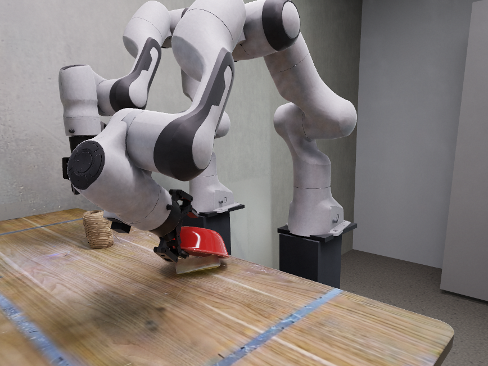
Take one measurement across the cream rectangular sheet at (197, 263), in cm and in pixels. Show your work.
Physical size ≈ 10.2 cm
Opposite edges: (175, 266), (219, 261)
Size in pixels = √((219 - 175)² + (266 - 261)²) = 44 px
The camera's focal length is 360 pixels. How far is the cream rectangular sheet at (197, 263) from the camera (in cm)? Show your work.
Distance from the camera = focal length · physical size / size in pixels = 360 · 10.2 / 44 = 83.5 cm
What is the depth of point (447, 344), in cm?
53.3
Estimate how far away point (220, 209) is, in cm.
138.4
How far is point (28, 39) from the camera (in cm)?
133.9
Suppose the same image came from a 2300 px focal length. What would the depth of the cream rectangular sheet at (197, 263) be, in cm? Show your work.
Distance from the camera = focal length · physical size / size in pixels = 2300 · 10.2 / 44 = 533.2 cm
